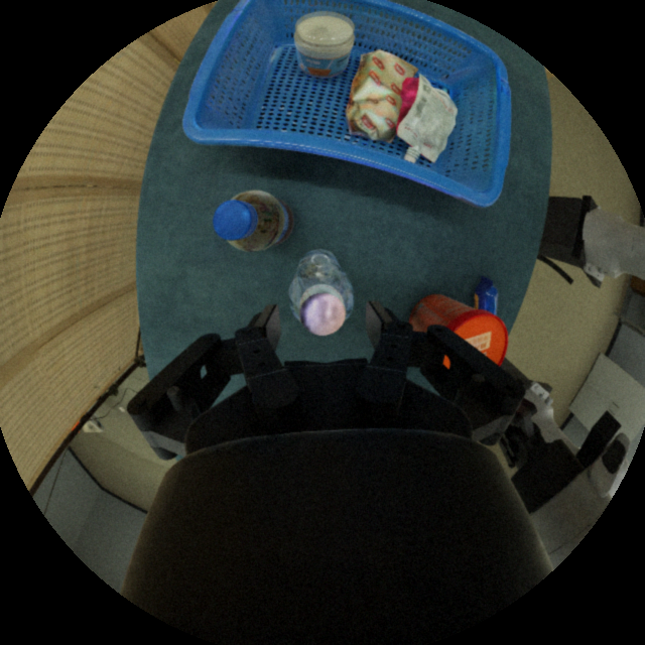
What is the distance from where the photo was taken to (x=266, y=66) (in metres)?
0.179

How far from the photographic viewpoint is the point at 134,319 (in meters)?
1.017

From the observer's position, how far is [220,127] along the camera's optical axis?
0.180 m

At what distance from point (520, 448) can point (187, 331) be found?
1.583 feet

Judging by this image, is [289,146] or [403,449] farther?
[289,146]

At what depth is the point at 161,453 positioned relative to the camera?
6.1cm

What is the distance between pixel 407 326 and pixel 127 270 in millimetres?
1222

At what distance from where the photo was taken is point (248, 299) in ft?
1.089

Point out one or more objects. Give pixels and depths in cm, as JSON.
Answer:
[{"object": "food package", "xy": [376, 112], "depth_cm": 20.0}, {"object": "white pouch", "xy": [415, 124], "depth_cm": 19.9}, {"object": "blue basket", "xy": [208, 124], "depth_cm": 15.8}]

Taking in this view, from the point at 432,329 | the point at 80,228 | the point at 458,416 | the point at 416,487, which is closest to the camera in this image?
the point at 416,487

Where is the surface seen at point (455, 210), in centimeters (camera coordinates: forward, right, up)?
(28.3, 19.8, 16.8)

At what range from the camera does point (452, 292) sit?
33.6 centimetres

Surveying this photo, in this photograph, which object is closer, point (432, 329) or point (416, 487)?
point (416, 487)

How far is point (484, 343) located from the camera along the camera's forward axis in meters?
0.236

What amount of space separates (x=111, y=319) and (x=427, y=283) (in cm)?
126.0

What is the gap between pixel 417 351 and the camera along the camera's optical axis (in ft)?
0.340

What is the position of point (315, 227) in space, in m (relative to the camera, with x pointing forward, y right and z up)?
(0.294, -0.009, 0.127)

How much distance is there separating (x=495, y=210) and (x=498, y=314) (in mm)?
193
